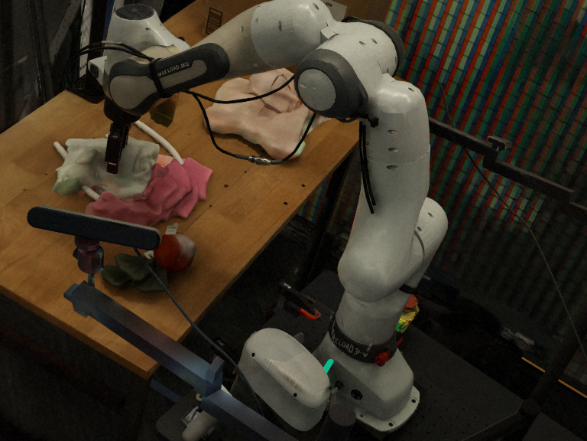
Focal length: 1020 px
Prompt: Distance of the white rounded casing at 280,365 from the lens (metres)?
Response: That's 1.71 m.

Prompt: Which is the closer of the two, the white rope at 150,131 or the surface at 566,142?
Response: Pretty sure it's the white rope at 150,131.

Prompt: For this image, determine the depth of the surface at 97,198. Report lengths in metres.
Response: Somewhere near 2.03 m.

